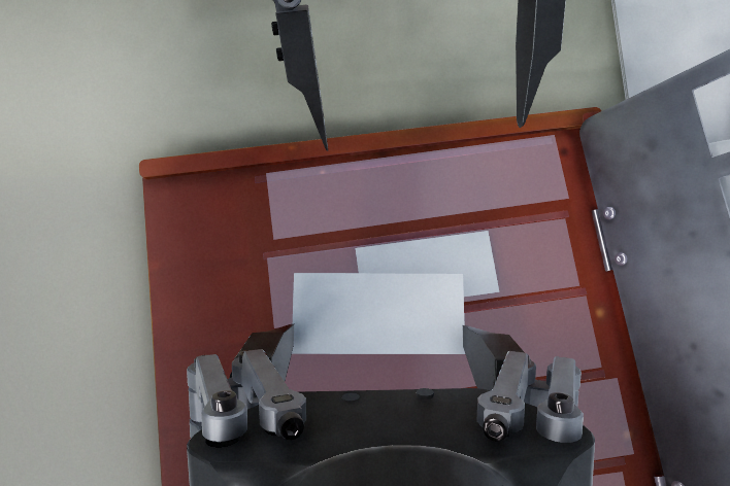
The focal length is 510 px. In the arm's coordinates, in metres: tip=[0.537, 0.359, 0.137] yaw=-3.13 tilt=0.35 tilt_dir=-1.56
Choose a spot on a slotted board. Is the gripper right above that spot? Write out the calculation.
Slotted board: pixel (664, 167)
Going straight down, the gripper lands at: (375, 331)
Error right in the image ≈ 0.146 m
Error up in the image ≈ 0.082 m
Image right, in the arm's axes = (cos(yaw), sin(yaw)) = (cos(-3.13), sin(-3.13)) = (-1.000, -0.012)
Image up, in the arm's axes = (-sin(yaw), cos(yaw)) = (0.012, -1.000)
Move = error right × image right + error up × image up = 0.146 × (-1.000, -0.012) + 0.082 × (0.012, -1.000) = (-0.145, -0.084) m
Goal = tip + move = (0.537, 0.359) + (-0.145, -0.084) = (0.392, 0.275) m
Length of the move = √((-0.145)² + (-0.084)²) = 0.168 m
Lined up (within 0.02 m)? 0.168 ≥ 0.02, so no
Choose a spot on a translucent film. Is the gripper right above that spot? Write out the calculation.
Translucent film: pixel (540, 258)
Going straight down, the gripper lands at: (375, 331)
Error right in the image ≈ 0.093 m
Error up in the image ≈ 0.041 m
Image right, in the arm's axes = (cos(yaw), sin(yaw)) = (cos(-3.13), sin(-3.13)) = (-1.000, -0.012)
Image up, in the arm's axes = (-sin(yaw), cos(yaw)) = (0.012, -1.000)
Move = error right × image right + error up × image up = 0.093 × (-1.000, -0.012) + 0.041 × (0.012, -1.000) = (-0.093, -0.042) m
Goal = tip + move = (0.537, 0.359) + (-0.093, -0.042) = (0.444, 0.317) m
Length of the move = √((-0.093)² + (-0.042)²) = 0.102 m
Lined up (within 0.02 m)? 0.102 ≥ 0.02, so no
